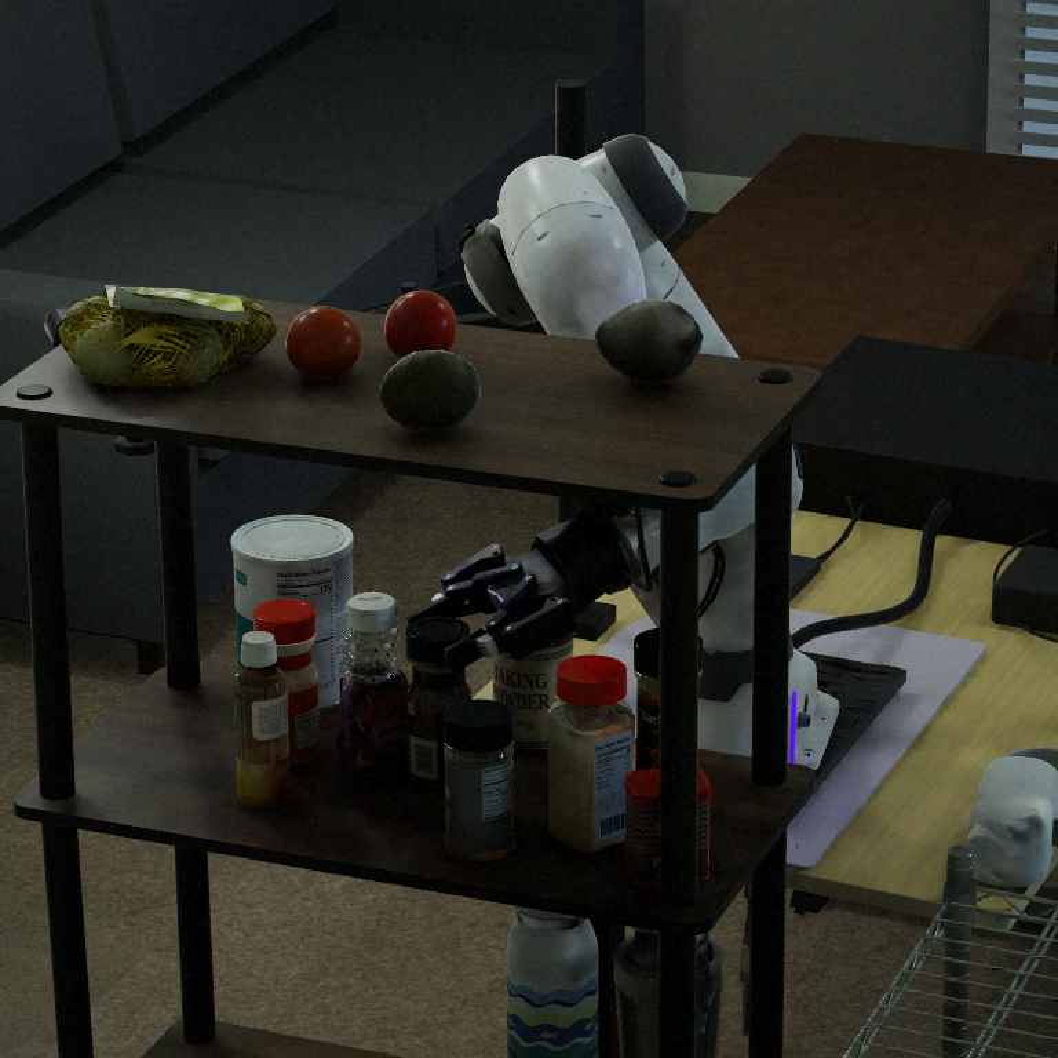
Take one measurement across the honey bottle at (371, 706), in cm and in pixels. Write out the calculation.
Physical size ≈ 12.3 cm
Endpoints: (370, 776), (373, 632)
Size in pixels = √((373 − 370)² + (776 − 632)²) = 144 px
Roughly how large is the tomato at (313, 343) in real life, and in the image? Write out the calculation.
Physical size ≈ 5.9 cm
Endpoints: (285, 343), (360, 343)
Size in pixels = 360 − 285 = 75 px
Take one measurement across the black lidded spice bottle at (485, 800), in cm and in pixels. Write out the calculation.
Physical size ≈ 5.3 cm
Endpoints: (445, 801), (512, 800)
Size in pixels = √((512 − 445)² + (801 − 800)²) = 67 px
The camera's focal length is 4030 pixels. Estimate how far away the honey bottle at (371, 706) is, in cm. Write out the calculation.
Distance from the camera = focal length × physical size ÷ size in pixels = 4030 × 12.3 ÷ 144 = 344.2 cm
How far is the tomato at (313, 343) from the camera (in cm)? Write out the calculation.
Distance from the camera = focal length × physical size ÷ size in pixels = 4030 × 5.9 ÷ 75 = 317.0 cm
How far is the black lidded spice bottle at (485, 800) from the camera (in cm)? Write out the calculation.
Distance from the camera = focal length × physical size ÷ size in pixels = 4030 × 5.3 ÷ 67 = 318.8 cm
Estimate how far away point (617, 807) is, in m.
3.176
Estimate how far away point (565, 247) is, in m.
3.511
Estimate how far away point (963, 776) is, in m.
4.106
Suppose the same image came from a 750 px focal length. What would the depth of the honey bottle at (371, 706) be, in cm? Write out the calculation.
Distance from the camera = focal length × physical size ÷ size in pixels = 750 × 12.3 ÷ 144 = 64.1 cm
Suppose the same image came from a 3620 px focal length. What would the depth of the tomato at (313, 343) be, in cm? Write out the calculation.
Distance from the camera = focal length × physical size ÷ size in pixels = 3620 × 5.9 ÷ 75 = 284.8 cm
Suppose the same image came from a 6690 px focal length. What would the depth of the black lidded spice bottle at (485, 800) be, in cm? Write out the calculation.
Distance from the camera = focal length × physical size ÷ size in pixels = 6690 × 5.3 ÷ 67 = 529.2 cm
